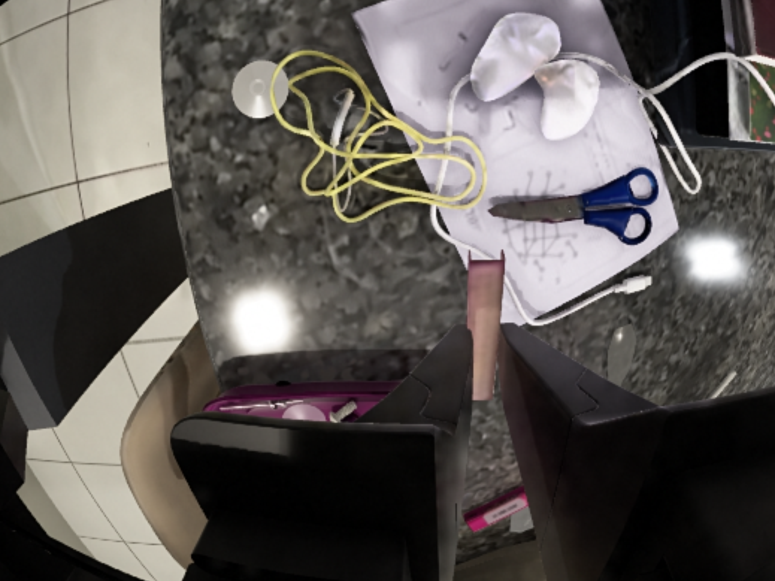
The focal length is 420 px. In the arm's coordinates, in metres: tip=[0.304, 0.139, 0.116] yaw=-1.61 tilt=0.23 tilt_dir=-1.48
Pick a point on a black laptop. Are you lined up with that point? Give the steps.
Black laptop: at (674, 24)
Spot straight below the gripper: (403, 228)
Gap right in the image ≈ 0.173 m
Gap up in the image ≈ 0.132 m
Image right, in the arm's axes = (cos(yaw), sin(yaw)) = (cos(-1.61), sin(-1.61)) = (-0.039, -0.999)
Image up, in the arm's axes = (-sin(yaw), cos(yaw)) = (0.999, -0.039)
Move = gap right * image right + gap up * image up = 0.173 * (-0.039, -0.999) + 0.132 * (0.999, -0.039) = (0.125, -0.178) m
Goal = tip + move = (0.304, 0.139) + (0.125, -0.178) = (0.429, -0.039) m
Length of the move = sqrt(0.125^2 + (-0.178)^2) = 0.218 m
Lined up (within 0.02 m)? 0.218 >= 0.02, so no
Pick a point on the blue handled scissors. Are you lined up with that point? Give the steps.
Blue handled scissors: at (548, 206)
Spot straight below the gripper: (403, 228)
Gap right in the image ≈ 0.087 m
Gap up in the image ≈ 0.009 m
Image right, in the arm's axes = (cos(yaw), sin(yaw)) = (cos(-1.61), sin(-1.61)) = (-0.039, -0.999)
Image up, in the arm's axes = (-sin(yaw), cos(yaw)) = (0.999, -0.039)
Move = gap right * image right + gap up * image up = 0.087 * (-0.039, -0.999) + 0.009 * (0.999, -0.039) = (0.006, -0.087) m
Goal = tip + move = (0.304, 0.139) + (0.006, -0.087) = (0.310, 0.052) m
Length of the move = sqrt(0.006^2 + (-0.087)^2) = 0.087 m
Lined up (within 0.02 m)? 0.087 >= 0.02, so no
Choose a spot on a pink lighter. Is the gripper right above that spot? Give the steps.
Pink lighter: at (512, 499)
Spot straight below the gripper: (403, 228)
Gap right in the image ≈ 0.076 m
Gap up in the image ≈ -0.235 m
Image right, in the arm's axes = (cos(yaw), sin(yaw)) = (cos(-1.61), sin(-1.61)) = (-0.039, -0.999)
Image up, in the arm's axes = (-sin(yaw), cos(yaw)) = (0.999, -0.039)
Move = gap right * image right + gap up * image up = 0.076 * (-0.039, -0.999) + (-0.235) * (0.999, -0.039) = (-0.238, -0.067) m
Goal = tip + move = (0.304, 0.139) + (-0.238, -0.067) = (0.066, 0.072) m
Length of the move = sqrt((-0.238)^2 + (-0.067)^2) = 0.247 m
Lined up (within 0.02 m)? 0.247 >= 0.02, so no
